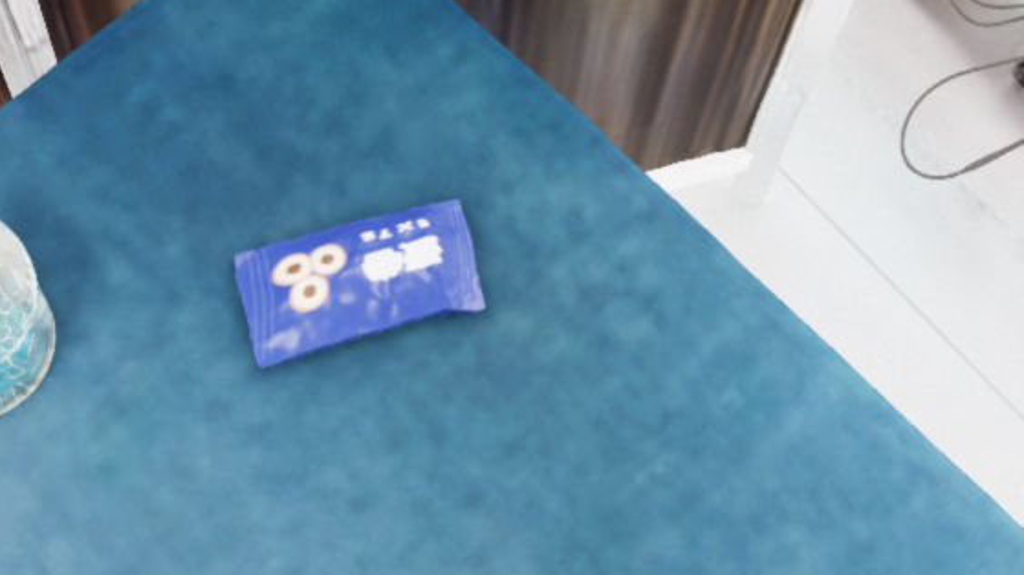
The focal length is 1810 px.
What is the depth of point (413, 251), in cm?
93.6
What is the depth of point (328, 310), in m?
0.927
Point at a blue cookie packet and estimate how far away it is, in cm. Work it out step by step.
Pixel: (383, 251)
Edges: (245, 311), (474, 251)
Size in the image = √((474 - 245)² + (311 - 251)²) = 237 px
Real size ≈ 12.3 cm
Depth = focal length · real size / size in the image = 1810 · 12.3 / 237 = 93.9 cm
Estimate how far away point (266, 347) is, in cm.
92.8
